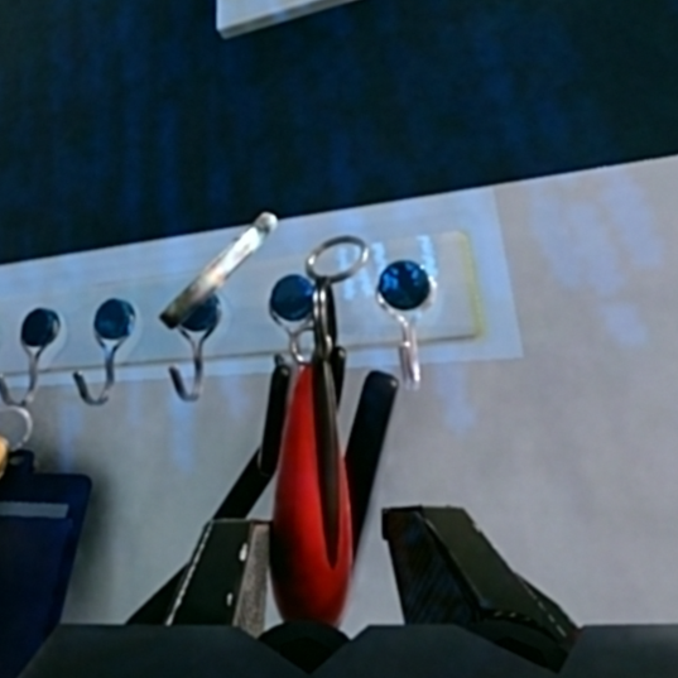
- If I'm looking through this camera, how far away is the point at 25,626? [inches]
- 7.1 in
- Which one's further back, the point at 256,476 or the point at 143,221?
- the point at 143,221
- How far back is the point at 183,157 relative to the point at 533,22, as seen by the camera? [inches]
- 1.5 in
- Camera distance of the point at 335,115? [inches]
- 7.4 in
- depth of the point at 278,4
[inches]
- 7.4 in
